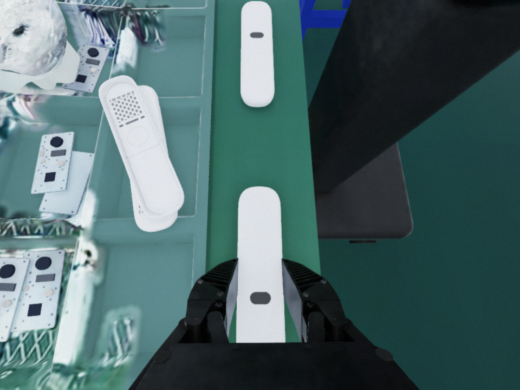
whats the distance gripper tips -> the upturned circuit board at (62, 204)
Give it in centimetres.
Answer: 20.1cm
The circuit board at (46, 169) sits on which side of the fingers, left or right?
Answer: left
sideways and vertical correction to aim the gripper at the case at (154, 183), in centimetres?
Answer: left 9.3cm; up 7.7cm
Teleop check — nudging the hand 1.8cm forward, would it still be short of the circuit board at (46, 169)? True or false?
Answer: true
